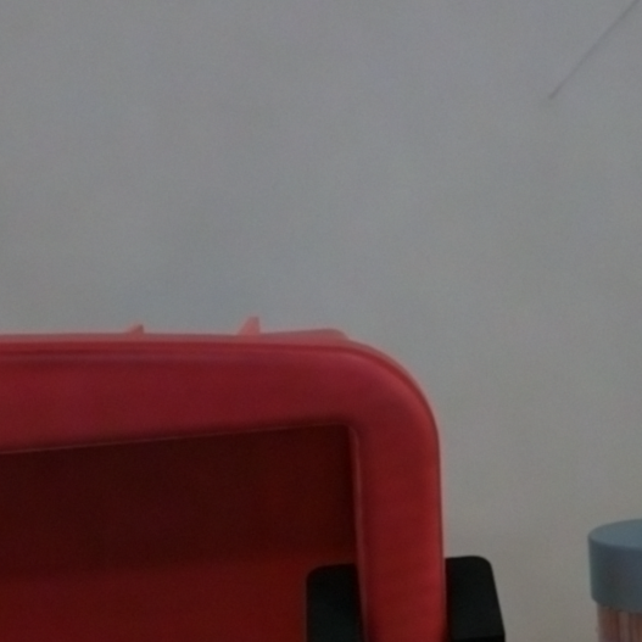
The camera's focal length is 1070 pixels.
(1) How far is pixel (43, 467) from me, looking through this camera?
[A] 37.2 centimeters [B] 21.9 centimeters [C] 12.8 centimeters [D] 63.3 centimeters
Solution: [B] 21.9 centimeters
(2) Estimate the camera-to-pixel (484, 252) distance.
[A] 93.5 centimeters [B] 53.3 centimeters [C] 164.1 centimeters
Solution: [B] 53.3 centimeters
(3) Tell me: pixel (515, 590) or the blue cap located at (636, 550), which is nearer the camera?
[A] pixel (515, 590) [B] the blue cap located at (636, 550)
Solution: [B] the blue cap located at (636, 550)
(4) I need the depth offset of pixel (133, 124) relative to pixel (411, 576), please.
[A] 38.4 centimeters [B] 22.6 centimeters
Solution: [A] 38.4 centimeters
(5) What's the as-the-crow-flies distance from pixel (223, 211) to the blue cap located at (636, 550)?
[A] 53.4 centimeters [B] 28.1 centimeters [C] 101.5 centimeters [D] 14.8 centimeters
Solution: [B] 28.1 centimeters
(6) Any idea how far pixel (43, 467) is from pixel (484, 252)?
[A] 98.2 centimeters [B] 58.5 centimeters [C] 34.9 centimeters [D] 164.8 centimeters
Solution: [C] 34.9 centimeters
